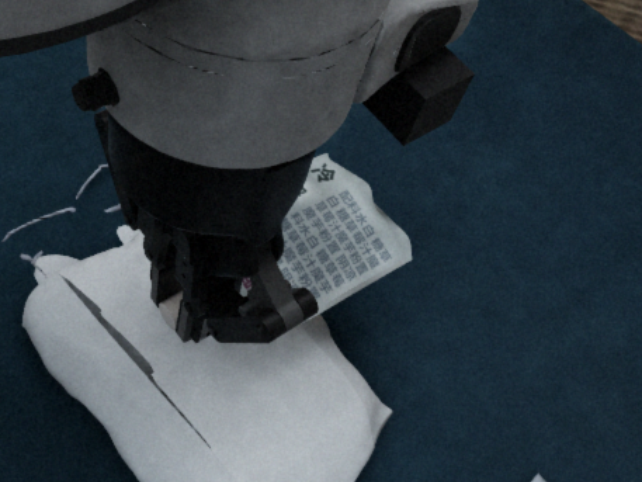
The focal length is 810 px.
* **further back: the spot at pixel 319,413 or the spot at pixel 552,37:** the spot at pixel 552,37
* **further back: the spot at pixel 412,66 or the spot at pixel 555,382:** the spot at pixel 555,382
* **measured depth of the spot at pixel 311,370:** 0.448 m
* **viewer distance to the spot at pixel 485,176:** 0.595 m
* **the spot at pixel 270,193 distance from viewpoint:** 0.273 m
